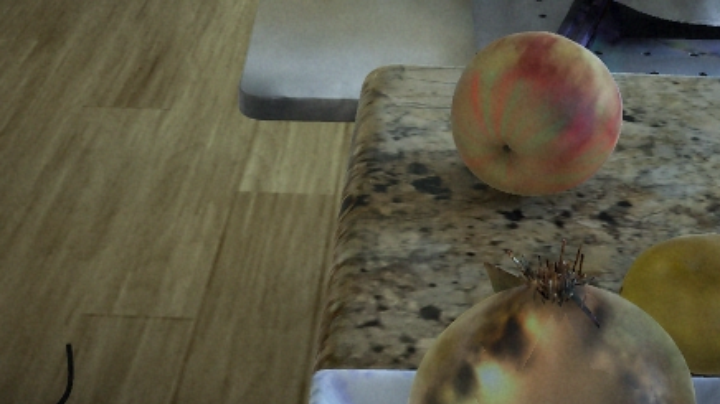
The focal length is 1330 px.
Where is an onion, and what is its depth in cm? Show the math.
Pixel: (628, 383)
Endpoints: (424, 357), (683, 357)
Size in the image = 683 - 424 = 259 px
True size ≈ 8.1 cm
Distance from the camera = focal length * true size / size in the image = 1330 * 8.1 / 259 = 41.6 cm
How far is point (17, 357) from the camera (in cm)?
206.4
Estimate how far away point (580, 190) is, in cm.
68.0
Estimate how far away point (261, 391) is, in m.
2.010
